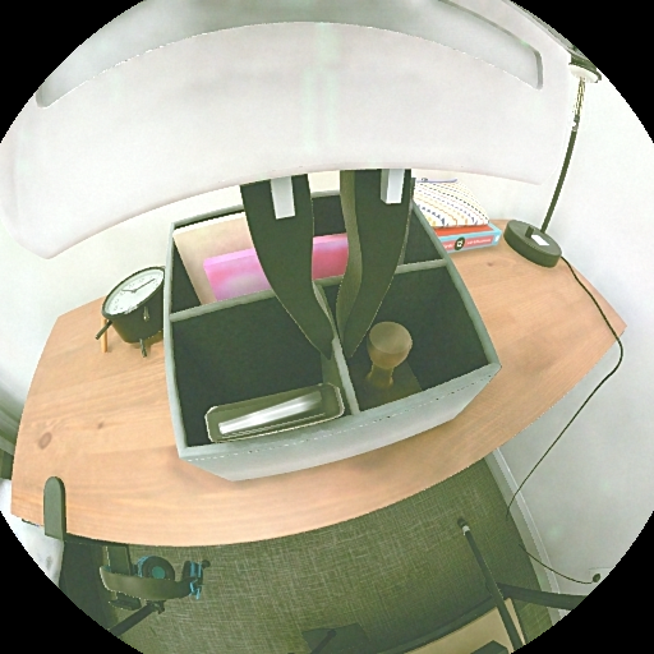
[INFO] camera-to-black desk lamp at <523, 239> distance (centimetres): 33.4
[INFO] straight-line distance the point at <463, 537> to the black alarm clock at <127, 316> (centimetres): 107.6
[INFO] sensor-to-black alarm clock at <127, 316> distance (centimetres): 20.8
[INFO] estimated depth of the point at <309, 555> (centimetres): 60.8
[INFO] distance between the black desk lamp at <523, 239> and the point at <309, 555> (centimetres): 101.0
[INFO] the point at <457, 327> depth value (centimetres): 15.3
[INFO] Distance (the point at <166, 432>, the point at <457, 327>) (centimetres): 24.4
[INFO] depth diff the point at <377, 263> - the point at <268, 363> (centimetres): -7.7
